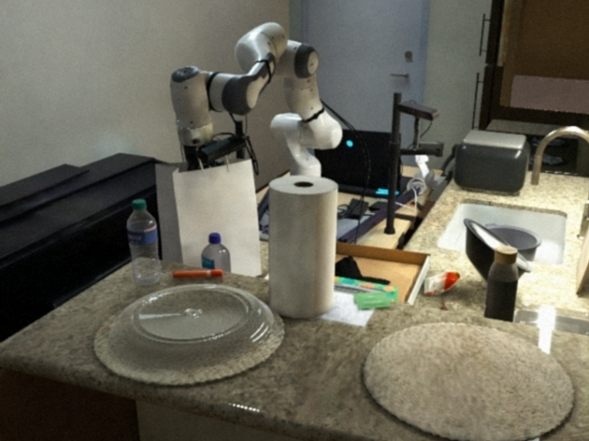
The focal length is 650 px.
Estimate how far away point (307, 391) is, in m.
1.169
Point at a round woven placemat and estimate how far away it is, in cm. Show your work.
Position in the image: (490, 371)
Edges: (362, 371), (574, 397)
Apparent span = √((574 − 362)² + (397 − 371)²) = 214 px
Real span ≈ 38.6 cm
Distance = focal length × real span ÷ apparent span = 650 × 38.6 ÷ 214 = 117.2 cm
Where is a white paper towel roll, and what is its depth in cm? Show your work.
Position in the image: (291, 291)
Edges: (302, 175), (302, 318)
Apparent span = 318 − 175 = 143 px
Real span ≈ 30.8 cm
Distance = focal length × real span ÷ apparent span = 650 × 30.8 ÷ 143 = 140.0 cm
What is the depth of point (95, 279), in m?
2.608
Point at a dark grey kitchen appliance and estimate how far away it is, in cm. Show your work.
Position in the image: (509, 168)
Edges: (454, 158), (528, 166)
Apparent span = √((528 − 454)² + (166 − 158)²) = 74 px
Real span ≈ 29.3 cm
Distance = focal length × real span ÷ apparent span = 650 × 29.3 ÷ 74 = 257.4 cm
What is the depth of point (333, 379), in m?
1.207
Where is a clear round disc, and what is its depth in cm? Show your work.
Position in the image: (191, 318)
Edges: (108, 335), (272, 316)
Apparent span = √((272 − 108)² + (335 − 316)²) = 165 px
Real span ≈ 32.8 cm
Distance = focal length × real span ÷ apparent span = 650 × 32.8 ÷ 165 = 129.2 cm
